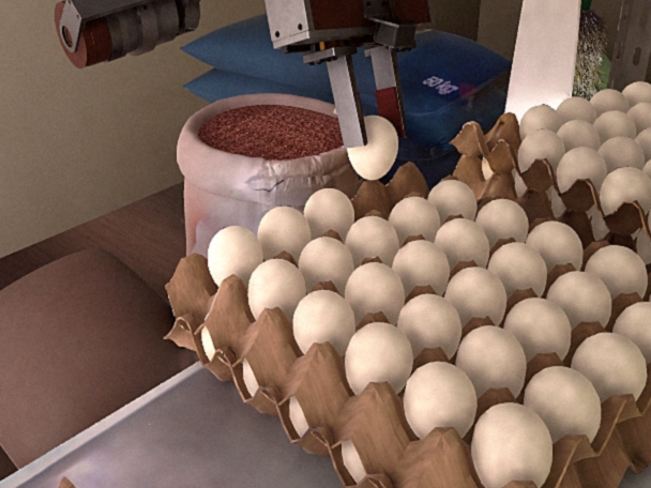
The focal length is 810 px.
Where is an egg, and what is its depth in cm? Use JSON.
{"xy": [372, 164], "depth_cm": 65.5}
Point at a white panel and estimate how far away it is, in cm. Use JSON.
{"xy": [543, 74], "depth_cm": 102.9}
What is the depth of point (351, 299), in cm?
56.0
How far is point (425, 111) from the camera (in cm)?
196.3
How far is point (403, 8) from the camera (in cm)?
67.1
